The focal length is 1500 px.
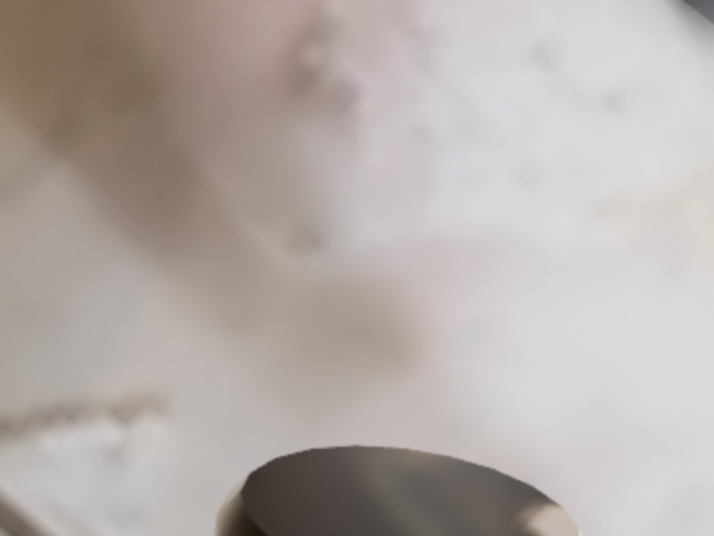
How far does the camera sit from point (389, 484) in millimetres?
129

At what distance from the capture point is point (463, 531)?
4.77 inches

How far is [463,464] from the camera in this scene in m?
0.136

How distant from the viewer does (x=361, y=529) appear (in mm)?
119

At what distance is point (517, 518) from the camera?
12.5 centimetres

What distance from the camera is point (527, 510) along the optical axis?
0.127 metres
